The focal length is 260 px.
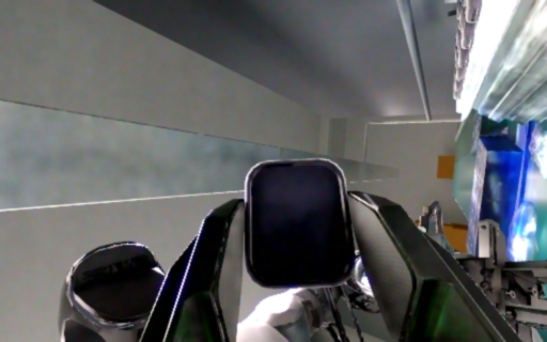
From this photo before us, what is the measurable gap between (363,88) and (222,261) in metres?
1.731

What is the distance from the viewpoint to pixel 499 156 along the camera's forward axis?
0.484m

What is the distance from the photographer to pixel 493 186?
50.1 centimetres

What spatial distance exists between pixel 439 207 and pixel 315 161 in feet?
0.702

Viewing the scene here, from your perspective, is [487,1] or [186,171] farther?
[186,171]

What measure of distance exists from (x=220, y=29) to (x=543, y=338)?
3.812 feet

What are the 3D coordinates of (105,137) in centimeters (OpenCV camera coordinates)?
(-34.3, -6.9, 52.4)

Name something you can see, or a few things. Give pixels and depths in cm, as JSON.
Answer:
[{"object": "blue container", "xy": [521, 131], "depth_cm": 48.5}, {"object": "watch case", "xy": [305, 205], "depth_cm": 10.2}, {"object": "tray", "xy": [496, 21], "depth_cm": 17.9}]

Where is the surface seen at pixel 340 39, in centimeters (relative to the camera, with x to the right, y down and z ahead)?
(26.4, -52.1, 101.4)

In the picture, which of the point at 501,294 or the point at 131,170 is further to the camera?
the point at 131,170

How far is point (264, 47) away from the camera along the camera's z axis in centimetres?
113.1

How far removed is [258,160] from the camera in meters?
0.965

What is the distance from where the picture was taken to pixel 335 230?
98 millimetres

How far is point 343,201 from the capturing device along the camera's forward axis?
0.099 m

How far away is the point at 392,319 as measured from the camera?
67 mm

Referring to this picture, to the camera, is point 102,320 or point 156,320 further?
point 102,320

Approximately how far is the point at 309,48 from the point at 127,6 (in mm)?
698

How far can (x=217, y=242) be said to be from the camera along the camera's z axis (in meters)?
0.067
